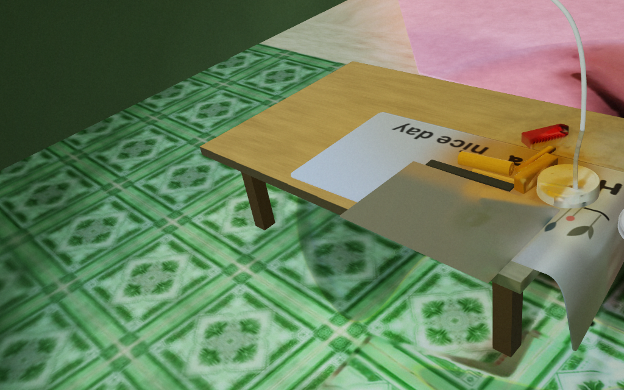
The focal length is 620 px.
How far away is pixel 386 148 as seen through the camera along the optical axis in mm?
1262

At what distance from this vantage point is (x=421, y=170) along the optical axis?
1.164 meters

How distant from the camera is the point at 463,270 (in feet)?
3.021

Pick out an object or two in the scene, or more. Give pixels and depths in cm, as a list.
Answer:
- yellow wooden block (526,178): 104.7 cm
- grey rectangular sheet (471,215): 102.7 cm
- pale round disc (585,191): 99.5 cm
- dark flat strip (498,185): 108.4 cm

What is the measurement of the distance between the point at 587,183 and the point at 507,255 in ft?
0.672

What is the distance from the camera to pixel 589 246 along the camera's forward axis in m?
0.945

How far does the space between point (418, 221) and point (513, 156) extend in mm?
262

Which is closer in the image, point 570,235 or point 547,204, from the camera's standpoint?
point 570,235

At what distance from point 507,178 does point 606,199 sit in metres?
0.162

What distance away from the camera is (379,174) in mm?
1186

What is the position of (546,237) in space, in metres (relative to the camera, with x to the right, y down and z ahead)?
(0.364, 0.067, 0.957)

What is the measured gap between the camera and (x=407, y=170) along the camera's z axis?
1172 millimetres

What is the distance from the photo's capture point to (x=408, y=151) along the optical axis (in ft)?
4.066

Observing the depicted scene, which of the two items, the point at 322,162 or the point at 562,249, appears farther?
the point at 322,162

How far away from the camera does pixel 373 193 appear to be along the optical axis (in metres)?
1.128

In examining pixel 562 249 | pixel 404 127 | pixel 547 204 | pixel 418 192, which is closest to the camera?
pixel 562 249

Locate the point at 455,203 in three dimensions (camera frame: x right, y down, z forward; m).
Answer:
(0.247, 0.014, 1.062)

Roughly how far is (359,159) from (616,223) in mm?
483
